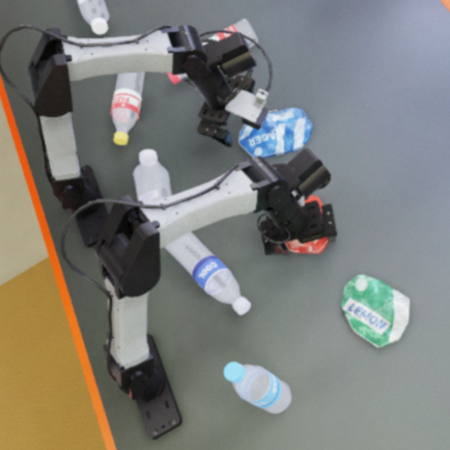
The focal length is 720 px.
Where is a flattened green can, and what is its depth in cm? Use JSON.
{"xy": [368, 317], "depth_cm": 130.0}
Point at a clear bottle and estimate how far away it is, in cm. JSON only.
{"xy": [254, 388], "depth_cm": 115.8}
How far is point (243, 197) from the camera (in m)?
1.129
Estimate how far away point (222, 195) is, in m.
1.111
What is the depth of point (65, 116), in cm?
131.6
